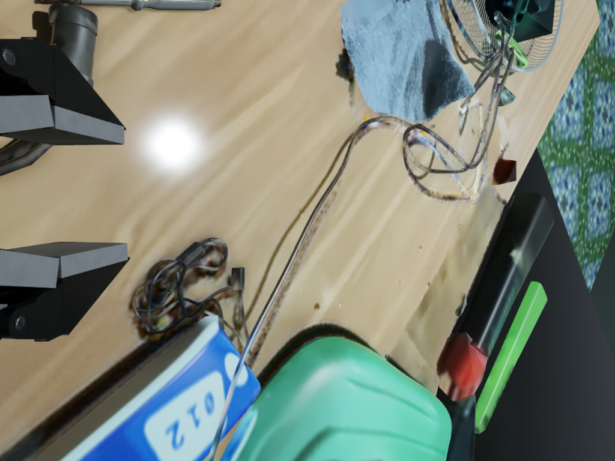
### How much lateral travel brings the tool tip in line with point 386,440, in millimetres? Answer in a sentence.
In the left-right direction, point 386,440 is displaced from the claw by 129 millimetres to the right.

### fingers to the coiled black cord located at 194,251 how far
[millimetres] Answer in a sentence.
From the fingertips, the distance to the coiled black cord located at 194,251 comes to 213 millimetres.

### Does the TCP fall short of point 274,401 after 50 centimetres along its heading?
no

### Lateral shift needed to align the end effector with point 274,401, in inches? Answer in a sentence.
I need to move sideways to line up with point 274,401, and the move is 0.7 inches to the right.

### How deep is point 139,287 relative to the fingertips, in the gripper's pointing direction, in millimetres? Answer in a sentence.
To be level with point 139,287, the gripper must still advance 183 millimetres.

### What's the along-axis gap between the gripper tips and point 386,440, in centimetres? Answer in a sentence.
In the gripper's forward direction, the gap from the tips to point 386,440 measures 32.5 centimetres.

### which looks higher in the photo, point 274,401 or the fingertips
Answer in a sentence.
The fingertips are higher in the photo.

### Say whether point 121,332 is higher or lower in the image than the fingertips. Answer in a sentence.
Point 121,332 is lower in the image.

